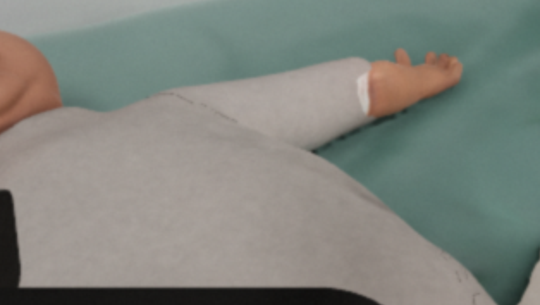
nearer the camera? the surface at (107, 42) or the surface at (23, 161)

the surface at (23, 161)

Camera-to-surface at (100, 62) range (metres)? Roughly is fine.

0.55 m

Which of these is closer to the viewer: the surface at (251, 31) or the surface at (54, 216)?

the surface at (54, 216)

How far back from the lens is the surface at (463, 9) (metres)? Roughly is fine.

0.57 m

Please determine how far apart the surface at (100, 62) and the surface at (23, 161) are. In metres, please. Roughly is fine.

0.22 m

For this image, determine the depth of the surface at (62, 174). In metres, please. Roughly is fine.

0.33 m

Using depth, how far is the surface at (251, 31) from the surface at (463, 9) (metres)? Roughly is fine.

0.14 m

